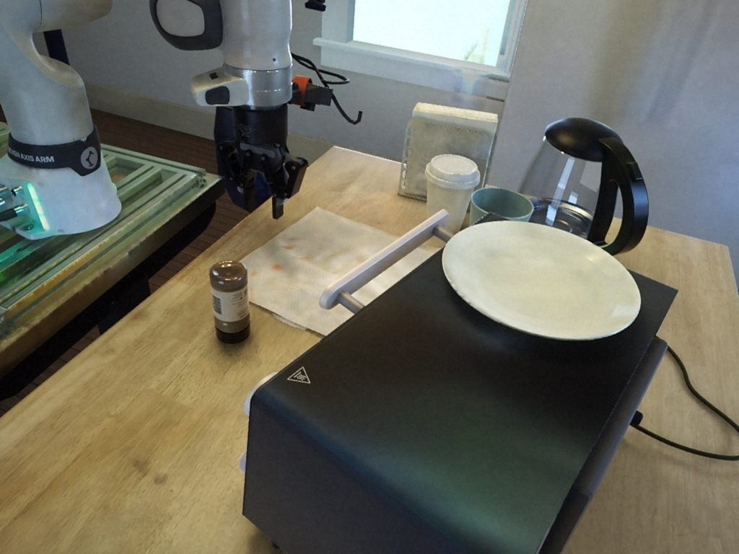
How far away from the viewer does the black power cord at pixel (645, 432) sit?
approximately 62.7 cm

Looking at this photo, what's the depth of the white plate at pixel (504, 281)?
approximately 50.2 cm

How wide is the spice bottle at pixel (228, 291) where the fingers would close on it?
approximately 4.2 cm

Estimate how far from the lens the white paper napkins at pixel (434, 115) is.
approximately 94.8 cm

Need to know how long the spice bottle at pixel (228, 291) is before moving on.
approximately 9.0 cm

Estimate the distance between the camera and the white lidded cup at pixel (449, 171).
approximately 88.8 cm

